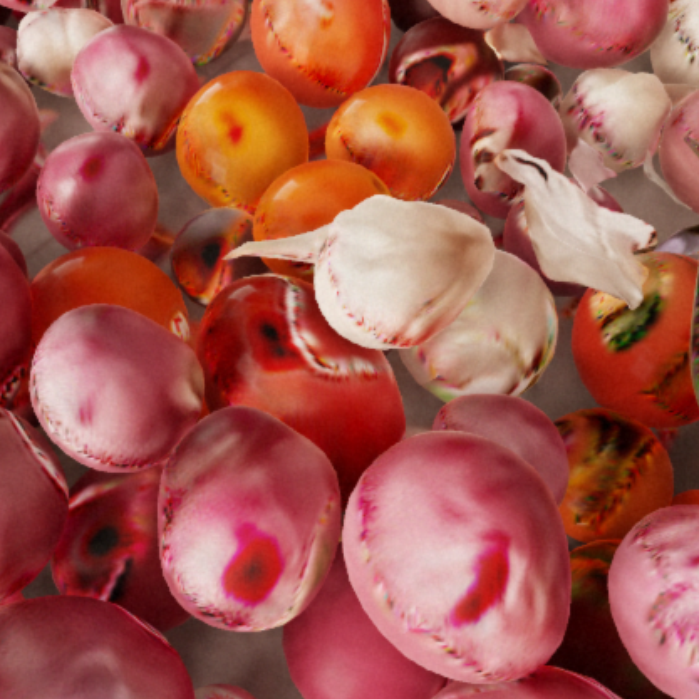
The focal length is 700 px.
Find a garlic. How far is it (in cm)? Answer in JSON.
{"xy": [398, 272], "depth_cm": 14.6}
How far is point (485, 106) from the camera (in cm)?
21.0
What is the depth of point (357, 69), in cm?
22.5
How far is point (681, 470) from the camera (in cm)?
19.7
